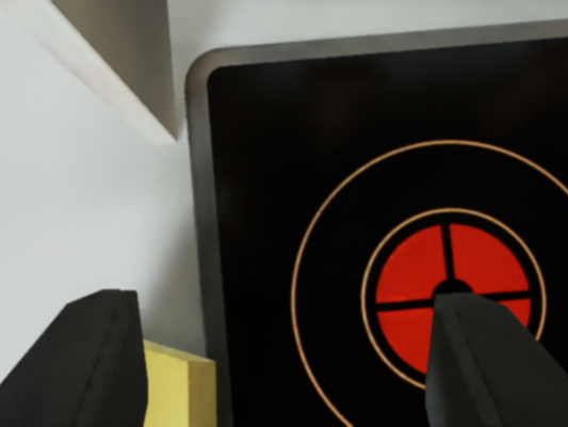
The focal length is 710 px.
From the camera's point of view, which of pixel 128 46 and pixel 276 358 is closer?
pixel 128 46

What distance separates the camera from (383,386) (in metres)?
0.234

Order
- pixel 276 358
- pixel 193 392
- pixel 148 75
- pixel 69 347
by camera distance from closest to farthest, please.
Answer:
pixel 69 347, pixel 193 392, pixel 148 75, pixel 276 358

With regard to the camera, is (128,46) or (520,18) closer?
(128,46)

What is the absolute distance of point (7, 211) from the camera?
0.244 m

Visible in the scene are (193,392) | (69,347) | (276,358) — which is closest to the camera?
(69,347)

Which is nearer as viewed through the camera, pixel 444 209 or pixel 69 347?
pixel 69 347

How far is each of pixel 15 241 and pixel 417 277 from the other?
0.136m

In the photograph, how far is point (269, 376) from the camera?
0.234m

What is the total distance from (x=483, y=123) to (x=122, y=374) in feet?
0.561

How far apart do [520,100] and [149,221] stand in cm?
13.3

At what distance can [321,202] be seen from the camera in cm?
24.0

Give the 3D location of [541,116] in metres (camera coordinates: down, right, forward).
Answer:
(-0.033, 0.088, 0.242)

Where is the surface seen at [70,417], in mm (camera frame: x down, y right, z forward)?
(27, -28, 94)

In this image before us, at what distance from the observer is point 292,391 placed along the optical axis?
9.21 inches

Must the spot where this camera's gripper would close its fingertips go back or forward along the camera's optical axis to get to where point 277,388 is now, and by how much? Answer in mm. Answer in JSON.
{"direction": "forward", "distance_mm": 104}

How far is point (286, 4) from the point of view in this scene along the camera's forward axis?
25.0cm

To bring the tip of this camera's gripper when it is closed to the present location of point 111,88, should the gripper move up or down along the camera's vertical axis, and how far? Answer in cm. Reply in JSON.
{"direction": "up", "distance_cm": 5.2}

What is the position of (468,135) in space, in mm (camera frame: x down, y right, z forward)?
(-27, 63, 241)

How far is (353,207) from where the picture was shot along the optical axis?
9.43 inches

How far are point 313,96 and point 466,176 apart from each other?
0.058m

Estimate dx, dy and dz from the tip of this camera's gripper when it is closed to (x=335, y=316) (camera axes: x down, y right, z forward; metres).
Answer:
(0.011, 0.016, 0.106)

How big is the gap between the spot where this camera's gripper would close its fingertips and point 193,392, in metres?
0.046

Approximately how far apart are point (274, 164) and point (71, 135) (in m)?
0.071

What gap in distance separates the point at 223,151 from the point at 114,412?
0.480 ft

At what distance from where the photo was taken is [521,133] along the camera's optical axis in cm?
24.1

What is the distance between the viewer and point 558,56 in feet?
0.800
